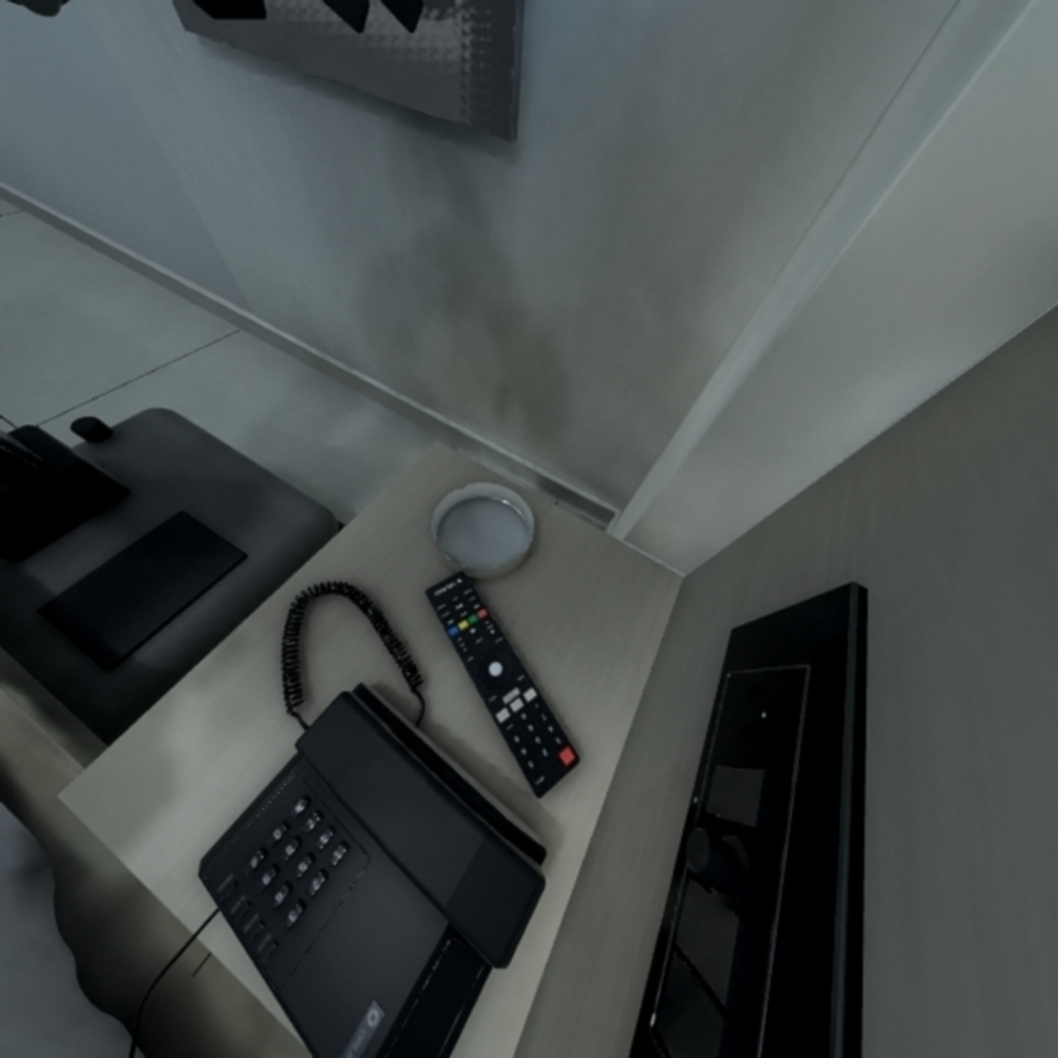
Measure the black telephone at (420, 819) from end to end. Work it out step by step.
Real size ≈ 19.2 cm
Opposite edges: (318, 717), (527, 926)
Apparent size = √((527 - 318)² + (926 - 717)²) = 296 px
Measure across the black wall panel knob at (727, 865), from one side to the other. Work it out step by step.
Real size ≈ 2.2 cm
Opposite edges: (706, 883), (750, 848)
Apparent size = √((750 - 706)² + (883 - 848)²) = 56 px
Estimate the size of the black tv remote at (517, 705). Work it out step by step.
Real size ≈ 20.6 cm
Opposite edges: (447, 578), (560, 781)
Apparent size = √((560 - 447)² + (781 - 578)²) = 232 px
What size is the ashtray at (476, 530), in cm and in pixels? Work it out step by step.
Real size ≈ 12.1 cm
Opposite edges: (431, 530), (533, 530)
Apparent size = 533 - 431 = 102 px
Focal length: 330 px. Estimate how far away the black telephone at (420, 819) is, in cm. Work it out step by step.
Depth = focal length × real size / apparent size = 330 × 19.2 / 296 = 21.4 cm
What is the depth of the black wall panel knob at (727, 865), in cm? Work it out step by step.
Depth = focal length × real size / apparent size = 330 × 2.2 / 56 = 13.0 cm
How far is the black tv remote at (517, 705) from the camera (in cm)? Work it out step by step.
Depth = focal length × real size / apparent size = 330 × 20.6 / 232 = 29.3 cm
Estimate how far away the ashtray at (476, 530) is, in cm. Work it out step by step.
Depth = focal length × real size / apparent size = 330 × 12.1 / 102 = 39.1 cm
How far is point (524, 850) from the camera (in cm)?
23.6
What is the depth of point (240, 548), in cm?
52.7
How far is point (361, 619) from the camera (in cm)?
33.9
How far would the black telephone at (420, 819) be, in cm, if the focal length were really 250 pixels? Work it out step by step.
Depth = focal length × real size / apparent size = 250 × 19.2 / 296 = 16.2 cm
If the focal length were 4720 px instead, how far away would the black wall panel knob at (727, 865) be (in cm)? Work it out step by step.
Depth = focal length × real size / apparent size = 4720 × 2.2 / 56 = 185.4 cm
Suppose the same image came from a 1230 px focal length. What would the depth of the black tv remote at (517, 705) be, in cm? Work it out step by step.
Depth = focal length × real size / apparent size = 1230 × 20.6 / 232 = 109.2 cm
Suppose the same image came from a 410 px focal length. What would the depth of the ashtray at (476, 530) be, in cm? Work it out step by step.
Depth = focal length × real size / apparent size = 410 × 12.1 / 102 = 48.6 cm
